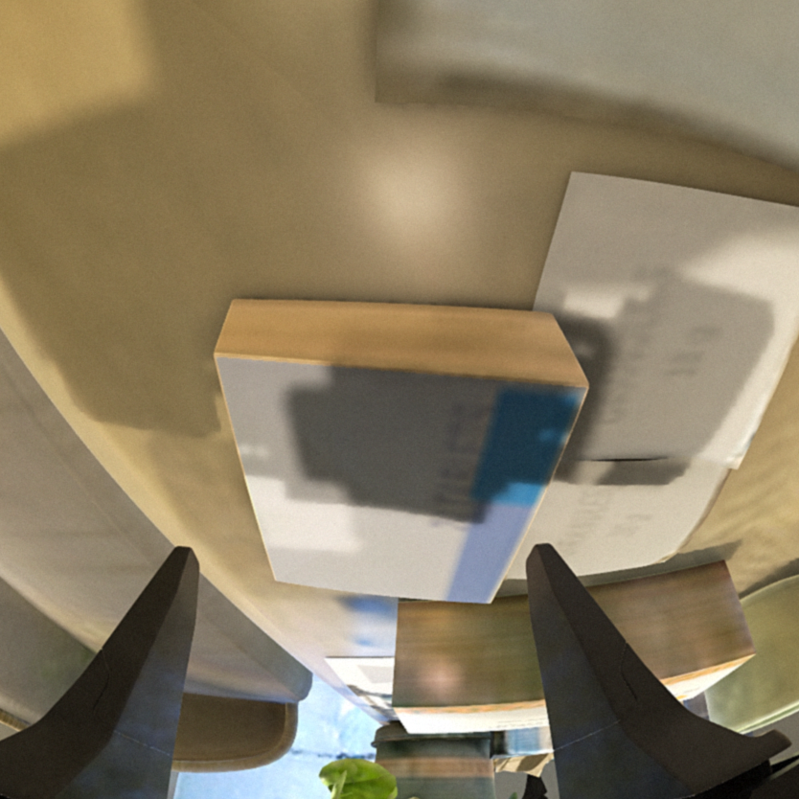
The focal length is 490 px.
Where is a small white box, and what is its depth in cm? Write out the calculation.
Pixel: (326, 441)
Edges: (234, 441), (560, 460)
Apparent span = sqrt((560 - 234)^2 + (460 - 441)^2) = 327 px
Physical span: about 7.4 cm
Depth = focal length * physical span / apparent span = 490 * 7.4 / 327 = 11.1 cm
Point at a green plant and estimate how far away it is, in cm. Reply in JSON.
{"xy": [440, 776], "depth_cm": 34.9}
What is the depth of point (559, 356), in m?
0.09
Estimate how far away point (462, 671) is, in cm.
17.1
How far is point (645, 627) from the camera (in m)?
0.16
